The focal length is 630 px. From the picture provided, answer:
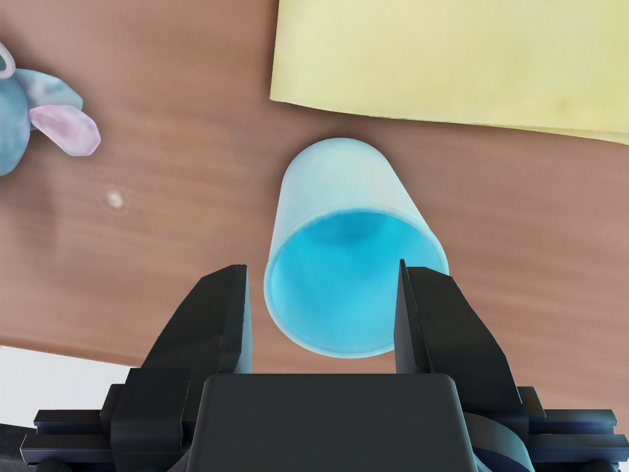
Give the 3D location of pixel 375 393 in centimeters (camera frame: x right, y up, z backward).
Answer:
(0.6, -1.7, -6.7)

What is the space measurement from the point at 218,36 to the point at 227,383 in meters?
0.149

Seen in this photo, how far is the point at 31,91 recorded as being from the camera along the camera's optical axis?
0.190 meters

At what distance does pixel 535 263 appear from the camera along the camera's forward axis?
0.243m

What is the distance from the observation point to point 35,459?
10.3cm

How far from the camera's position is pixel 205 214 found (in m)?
0.225

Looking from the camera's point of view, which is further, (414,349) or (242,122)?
(242,122)

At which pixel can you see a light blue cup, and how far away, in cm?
(325, 269), 21.3 cm

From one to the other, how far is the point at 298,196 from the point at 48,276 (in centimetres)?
11.2

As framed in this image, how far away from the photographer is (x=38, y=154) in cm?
21.1

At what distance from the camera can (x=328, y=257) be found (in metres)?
0.219

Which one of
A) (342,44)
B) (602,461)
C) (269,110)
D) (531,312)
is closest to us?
(602,461)

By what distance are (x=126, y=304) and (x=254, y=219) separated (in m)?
0.062

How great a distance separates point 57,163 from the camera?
0.213 m

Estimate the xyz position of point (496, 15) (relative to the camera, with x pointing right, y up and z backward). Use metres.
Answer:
(0.054, 0.065, -0.187)

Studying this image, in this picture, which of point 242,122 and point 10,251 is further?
point 10,251

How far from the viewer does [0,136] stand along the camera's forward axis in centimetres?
18.5
